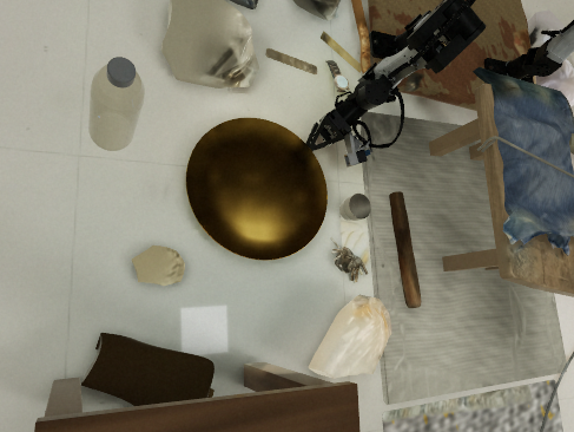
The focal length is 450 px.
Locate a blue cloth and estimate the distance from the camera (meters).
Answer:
[529, 192], 1.021 meters

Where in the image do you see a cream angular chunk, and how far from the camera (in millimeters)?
[356, 347], 990 millimeters

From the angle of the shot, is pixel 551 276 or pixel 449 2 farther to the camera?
pixel 551 276

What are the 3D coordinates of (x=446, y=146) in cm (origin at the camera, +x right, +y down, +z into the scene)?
(43.5, -18.8, 123.2)

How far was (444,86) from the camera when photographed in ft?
4.242

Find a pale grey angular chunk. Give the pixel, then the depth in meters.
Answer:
[200,57], 1.007 meters

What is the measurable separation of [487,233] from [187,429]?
3.496 ft

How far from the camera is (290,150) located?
1.061 m

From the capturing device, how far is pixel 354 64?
1.242 meters

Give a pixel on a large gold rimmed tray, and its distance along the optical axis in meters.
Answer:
(263, 159), 1.023 meters

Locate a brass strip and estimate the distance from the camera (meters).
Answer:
(349,60), 1.237 meters

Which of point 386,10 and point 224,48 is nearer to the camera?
point 224,48

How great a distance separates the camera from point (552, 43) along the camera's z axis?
1.263 m

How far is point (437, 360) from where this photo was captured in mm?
1163

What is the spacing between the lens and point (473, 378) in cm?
119.9

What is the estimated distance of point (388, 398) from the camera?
108.3cm

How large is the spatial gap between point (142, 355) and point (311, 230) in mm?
453

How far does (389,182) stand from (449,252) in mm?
262

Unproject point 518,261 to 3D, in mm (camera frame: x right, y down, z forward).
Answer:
(500, 98, 974)

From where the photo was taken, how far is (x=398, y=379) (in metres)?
1.105

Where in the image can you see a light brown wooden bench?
[529, 272]

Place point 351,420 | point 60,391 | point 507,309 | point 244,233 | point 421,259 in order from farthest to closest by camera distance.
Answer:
1. point 507,309
2. point 421,259
3. point 244,233
4. point 60,391
5. point 351,420

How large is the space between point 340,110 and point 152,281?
0.570m
